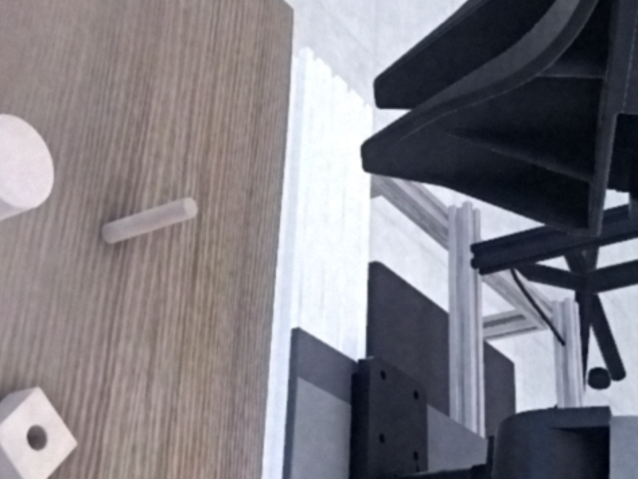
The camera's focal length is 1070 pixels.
[request] Check whether the cube at [19, 437] lies at a greater depth than the thin wooden stick at [150, 218].
[reply] No
[request] How far is the surface at [520, 253] from me, looking through this camera? Tell me briefly.
[reply] Around 81.6 centimeters.
[request] Check whether the distance from the camera to the surface at [479, 271] exceeds 160 centimeters.
[reply] No
[request] Say the depth of the surface at [272, 163]. Answer in a sentence.
[reply] That's 61.5 centimeters.
